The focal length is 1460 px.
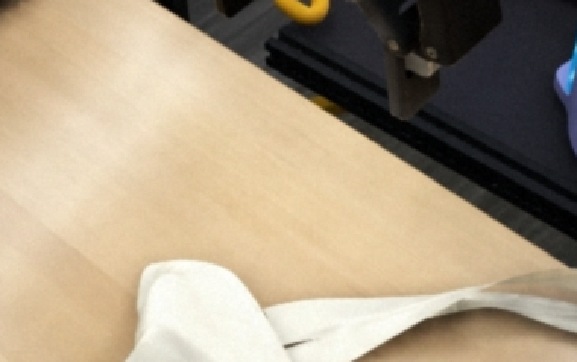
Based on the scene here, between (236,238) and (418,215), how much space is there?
0.360 ft

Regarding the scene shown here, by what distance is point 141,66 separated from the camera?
96.7 centimetres

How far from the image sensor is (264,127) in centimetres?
92.6

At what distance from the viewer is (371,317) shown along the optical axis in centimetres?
80.7

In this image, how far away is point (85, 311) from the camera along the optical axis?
832mm

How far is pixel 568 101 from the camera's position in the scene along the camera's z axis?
3.434 feet

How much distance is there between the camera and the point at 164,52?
38.41 inches

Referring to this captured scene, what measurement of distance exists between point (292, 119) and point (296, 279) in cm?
12.9

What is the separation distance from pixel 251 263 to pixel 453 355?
131 millimetres

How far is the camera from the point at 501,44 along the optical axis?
110.7 cm

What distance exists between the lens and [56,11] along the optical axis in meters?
1.007

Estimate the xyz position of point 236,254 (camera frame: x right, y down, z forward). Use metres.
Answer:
(-0.031, 0.043, 0.857)

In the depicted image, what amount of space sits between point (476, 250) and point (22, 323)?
26.6cm

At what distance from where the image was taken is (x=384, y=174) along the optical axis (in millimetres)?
896

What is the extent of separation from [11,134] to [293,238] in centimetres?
20.2

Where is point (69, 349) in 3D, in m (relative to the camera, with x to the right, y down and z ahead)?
(-0.123, 0.094, 0.815)

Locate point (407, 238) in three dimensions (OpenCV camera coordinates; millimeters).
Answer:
(70, 34, 862)

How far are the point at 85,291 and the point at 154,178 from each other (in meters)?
0.094
